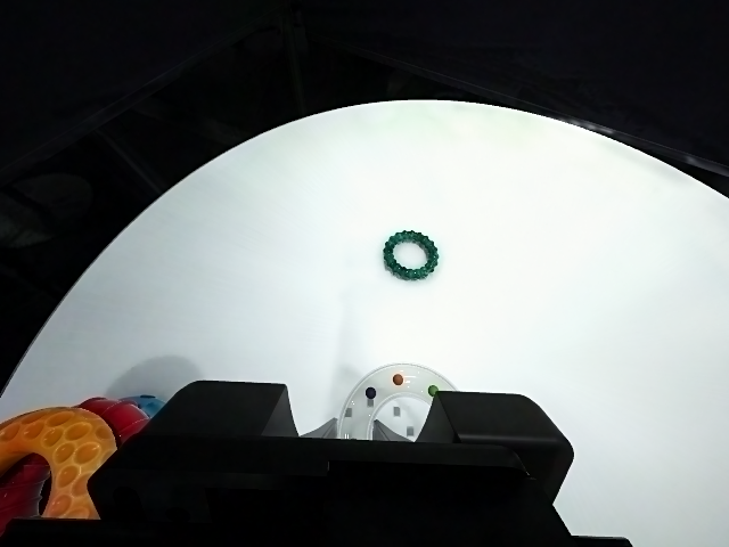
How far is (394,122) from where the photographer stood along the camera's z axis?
15.76 inches

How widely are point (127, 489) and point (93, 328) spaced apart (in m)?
0.301

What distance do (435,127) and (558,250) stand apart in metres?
0.271

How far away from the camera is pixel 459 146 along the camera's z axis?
37.8 centimetres

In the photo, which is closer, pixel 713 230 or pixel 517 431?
pixel 517 431

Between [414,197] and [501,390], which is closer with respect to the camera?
[501,390]

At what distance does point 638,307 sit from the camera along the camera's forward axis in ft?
0.863

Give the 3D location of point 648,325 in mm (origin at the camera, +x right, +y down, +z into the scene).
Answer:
(306, 56, 254)

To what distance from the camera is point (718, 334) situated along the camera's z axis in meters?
0.252

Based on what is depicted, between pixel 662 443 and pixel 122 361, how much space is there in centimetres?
48.6

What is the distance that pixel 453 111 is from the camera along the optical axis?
42.3 cm

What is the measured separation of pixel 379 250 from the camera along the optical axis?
0.283 m

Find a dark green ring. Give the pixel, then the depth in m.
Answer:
(393, 242), 0.277 m

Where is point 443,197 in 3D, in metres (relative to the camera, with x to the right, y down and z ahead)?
(0.109, -0.105, 0.326)

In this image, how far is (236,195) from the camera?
31.3 cm

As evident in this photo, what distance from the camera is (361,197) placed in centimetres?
32.0

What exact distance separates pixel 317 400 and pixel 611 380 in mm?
280
